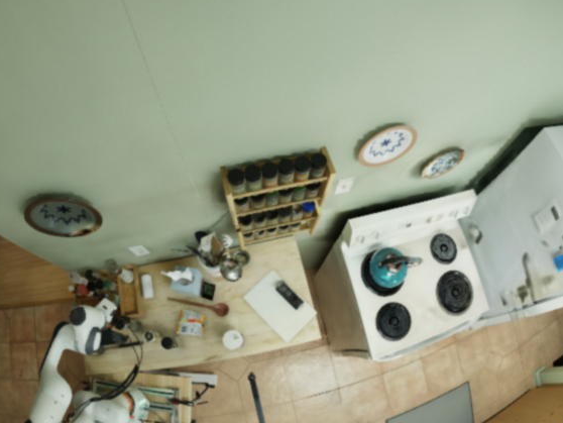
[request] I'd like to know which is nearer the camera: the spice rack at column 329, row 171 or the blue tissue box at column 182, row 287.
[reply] spice rack
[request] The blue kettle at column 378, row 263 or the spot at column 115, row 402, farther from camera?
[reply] blue kettle at column 378, row 263
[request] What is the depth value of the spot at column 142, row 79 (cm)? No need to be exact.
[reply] 52
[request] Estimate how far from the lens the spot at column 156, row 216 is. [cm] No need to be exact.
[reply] 104
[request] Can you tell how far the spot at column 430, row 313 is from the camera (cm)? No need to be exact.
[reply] 141
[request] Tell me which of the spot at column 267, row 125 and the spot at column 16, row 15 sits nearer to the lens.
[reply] spot at column 16, row 15
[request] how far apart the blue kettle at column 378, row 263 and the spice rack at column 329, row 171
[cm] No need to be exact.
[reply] 69
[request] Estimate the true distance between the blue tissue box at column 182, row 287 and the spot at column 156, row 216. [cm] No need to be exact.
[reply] 40
